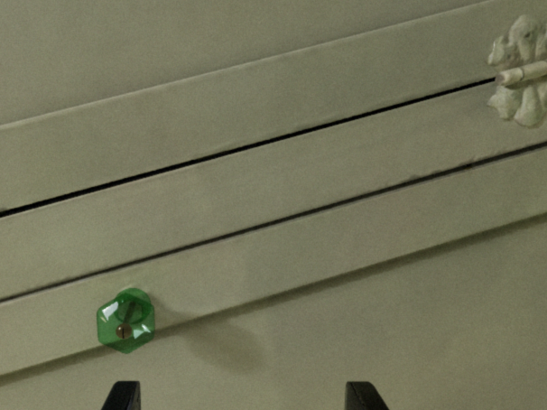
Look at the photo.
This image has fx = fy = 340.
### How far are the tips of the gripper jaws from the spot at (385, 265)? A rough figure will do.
Approximately 6 inches

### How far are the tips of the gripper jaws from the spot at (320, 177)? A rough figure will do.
Approximately 5 inches

